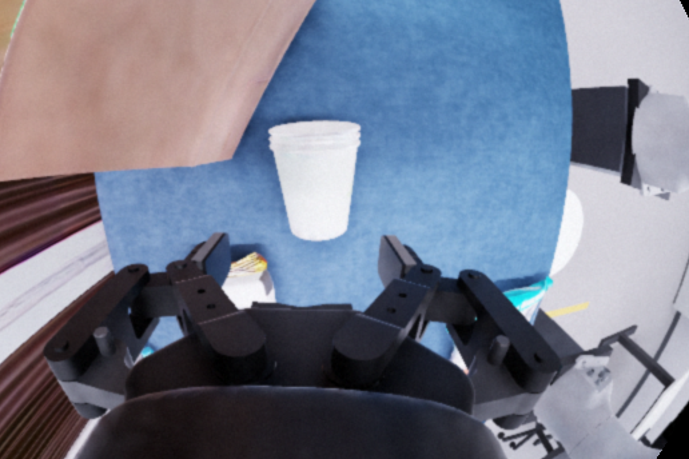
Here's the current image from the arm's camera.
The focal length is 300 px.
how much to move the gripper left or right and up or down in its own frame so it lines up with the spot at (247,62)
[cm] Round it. left 4, up 11
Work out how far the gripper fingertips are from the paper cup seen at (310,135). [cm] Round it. 9
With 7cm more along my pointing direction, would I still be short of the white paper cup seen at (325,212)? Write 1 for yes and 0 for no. 1
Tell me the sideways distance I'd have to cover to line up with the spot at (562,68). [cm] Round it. right 32
